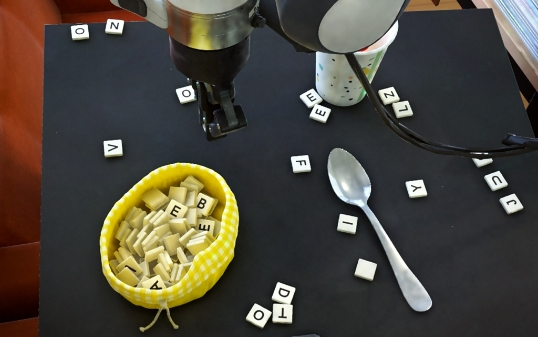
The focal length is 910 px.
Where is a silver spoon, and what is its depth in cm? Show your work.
Position in the image: (340, 178)
Edges: (333, 149), (416, 311)
Size in the image = √((416 - 333)² + (311 - 149)²) = 182 px
Physical size ≈ 19.3 cm
Distance from the camera = focal length · physical size / size in the image = 910 · 19.3 / 182 = 96.5 cm
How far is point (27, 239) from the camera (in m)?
1.217
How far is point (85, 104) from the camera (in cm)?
100.9
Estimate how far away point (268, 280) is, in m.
0.910
